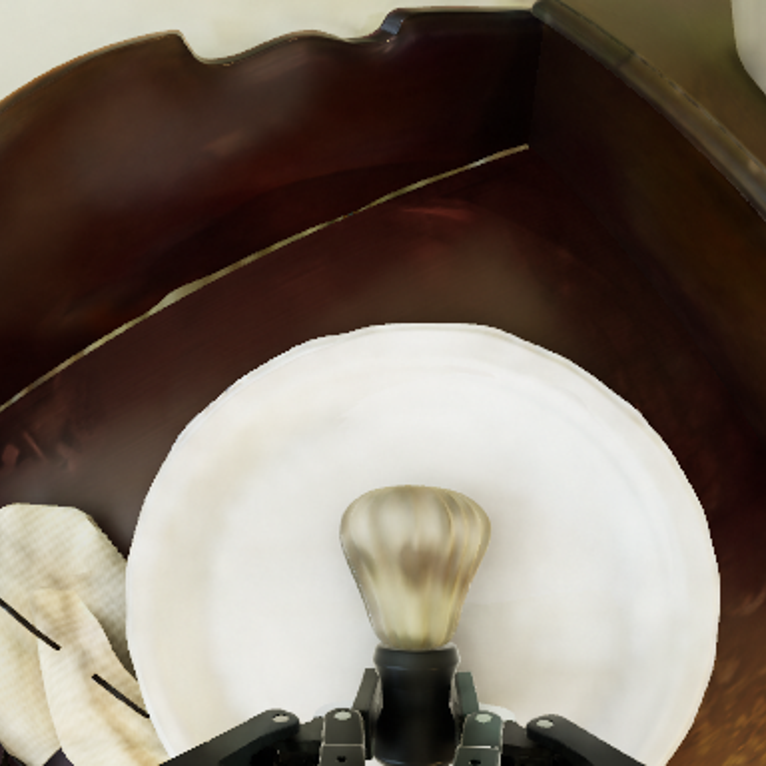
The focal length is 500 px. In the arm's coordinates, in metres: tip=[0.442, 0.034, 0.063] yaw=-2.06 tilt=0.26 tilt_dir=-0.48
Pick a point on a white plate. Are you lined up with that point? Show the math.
White plate: at (583, 535)
Spot straight below the gripper: (419, 684)
Error right in the image ~ 0.071 m
Error up in the image ~ 0.064 m
Image right, in the arm's axes = (cos(yaw), sin(yaw)) = (cos(-2.06), sin(-2.06)) = (-0.470, -0.883)
Image up, in the arm's axes = (-sin(yaw), cos(yaw)) = (0.883, -0.470)
Move = error right * image right + error up * image up = 0.071 * (-0.470, -0.883) + 0.064 * (0.883, -0.470) = (0.023, -0.093) m
Target = tip + move = (0.442, 0.034) + (0.023, -0.093) = (0.465, -0.059) m
Length of the move = sqrt(0.023**2 + (-0.093)**2) = 0.096 m
Lined up (within 0.02 m)? 0.096 >= 0.02, so no
